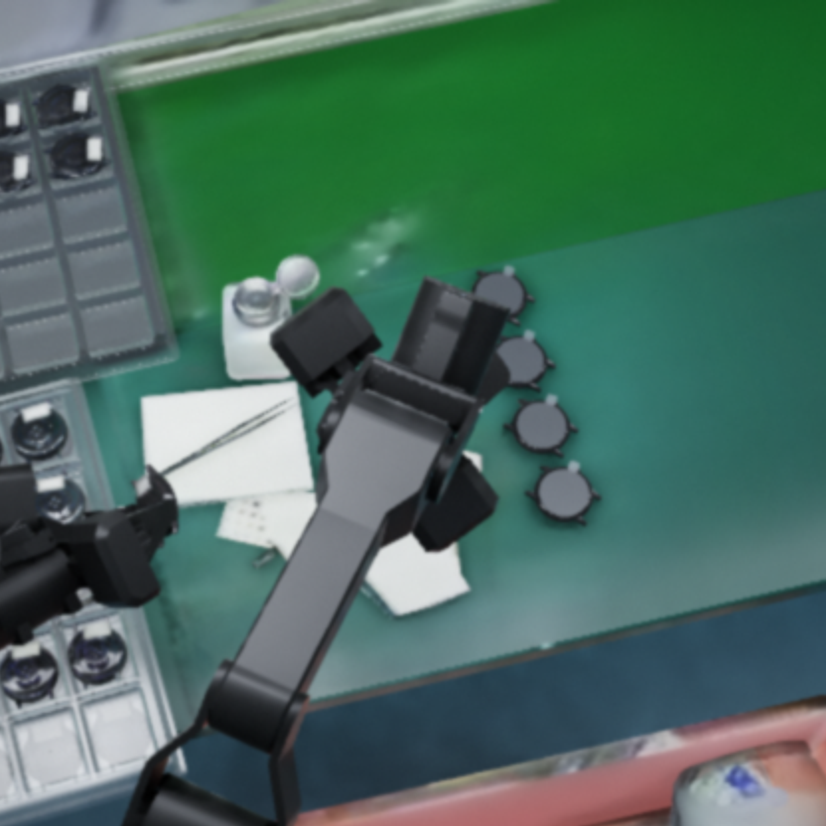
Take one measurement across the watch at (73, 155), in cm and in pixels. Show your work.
Actual span ≈ 4.6 cm
Opposite edges: (49, 162), (102, 148)
Apparent span = √((102 − 49)² + (162 − 148)²) = 55 px
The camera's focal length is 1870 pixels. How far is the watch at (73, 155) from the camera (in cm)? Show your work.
Depth = focal length × actual span ÷ apparent span = 1870 × 4.6 ÷ 55 = 156.4 cm
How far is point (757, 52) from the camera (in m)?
1.61
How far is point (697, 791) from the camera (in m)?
1.66
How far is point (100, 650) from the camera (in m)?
1.39
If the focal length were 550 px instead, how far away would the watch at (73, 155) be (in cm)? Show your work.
Depth = focal length × actual span ÷ apparent span = 550 × 4.6 ÷ 55 = 46.0 cm
